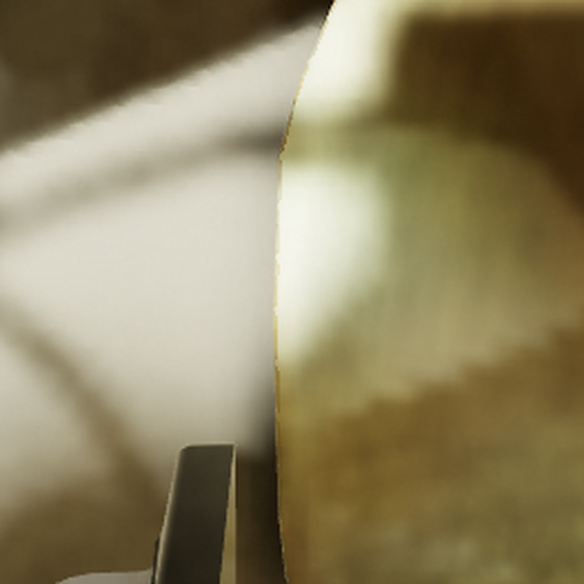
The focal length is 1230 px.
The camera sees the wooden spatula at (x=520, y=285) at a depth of 17.6 cm.
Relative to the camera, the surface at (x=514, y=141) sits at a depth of 17.9 cm.
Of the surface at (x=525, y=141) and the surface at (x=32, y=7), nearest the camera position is the surface at (x=525, y=141).
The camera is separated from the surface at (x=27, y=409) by 20.2 cm.
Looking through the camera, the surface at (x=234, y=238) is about 20.0 cm away.
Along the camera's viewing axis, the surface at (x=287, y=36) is 20.5 cm out.
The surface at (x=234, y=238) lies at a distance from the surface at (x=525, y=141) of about 5.0 cm.
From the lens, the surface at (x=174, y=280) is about 20.0 cm away.
